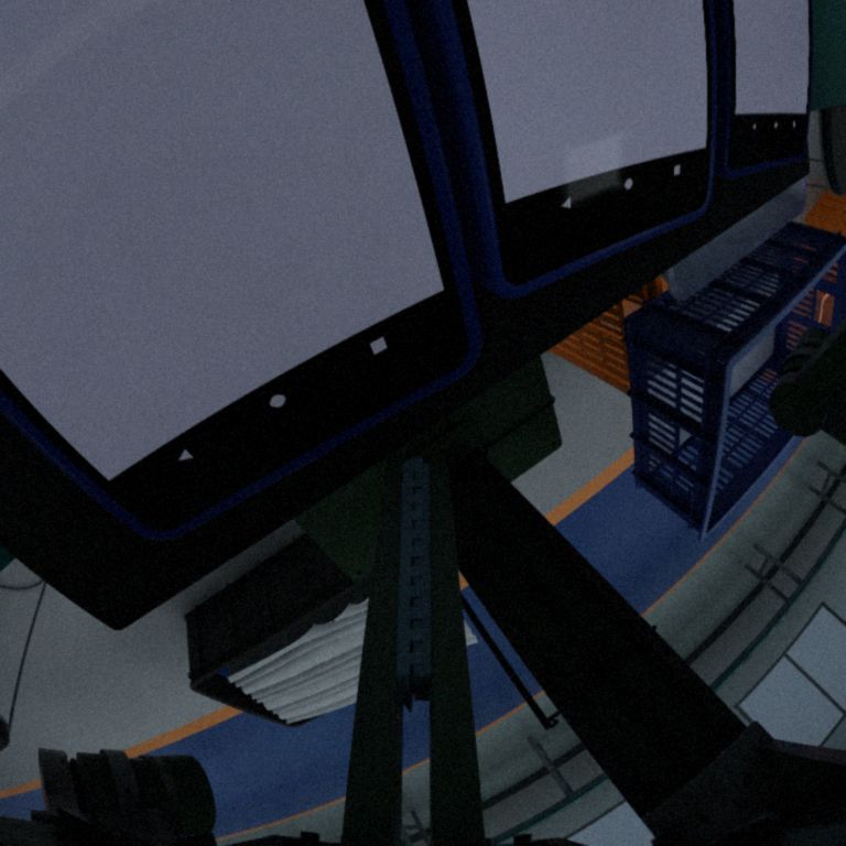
What is the depth gap between the gripper fingertips and pixel (x=758, y=206), along the approach direction only? 3.6 inches from the fingertips.
In a straight line, how far is pixel (x=552, y=210) from the fingertips? The gap is 2.7 inches.
How far away from the fingertips is pixel (x=762, y=112)? Roughly 6.2 inches.
is pixel (x=758, y=206) more right than the gripper fingers Yep.
